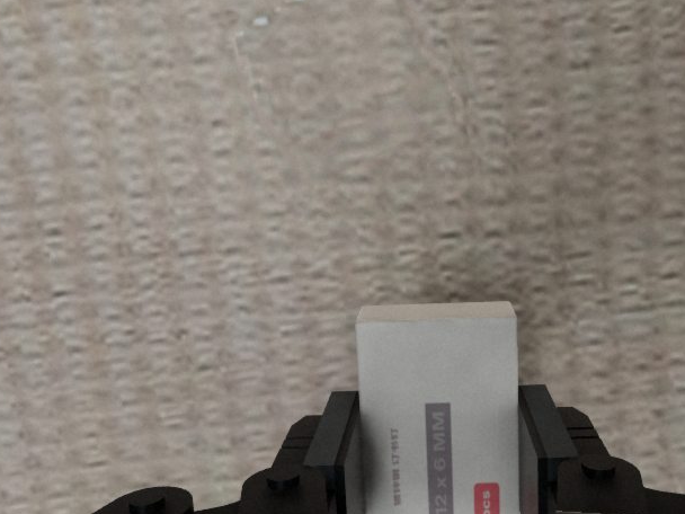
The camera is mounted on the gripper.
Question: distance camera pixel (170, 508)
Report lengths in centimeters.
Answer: 10.7 cm

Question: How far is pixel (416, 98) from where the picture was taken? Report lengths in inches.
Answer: 7.3 in

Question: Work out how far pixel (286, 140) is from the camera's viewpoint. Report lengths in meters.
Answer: 0.192 m

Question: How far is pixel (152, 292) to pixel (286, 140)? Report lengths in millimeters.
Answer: 54 mm

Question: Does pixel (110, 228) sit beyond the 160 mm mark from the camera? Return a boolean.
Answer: True

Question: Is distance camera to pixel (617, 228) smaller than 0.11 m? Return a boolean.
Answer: False

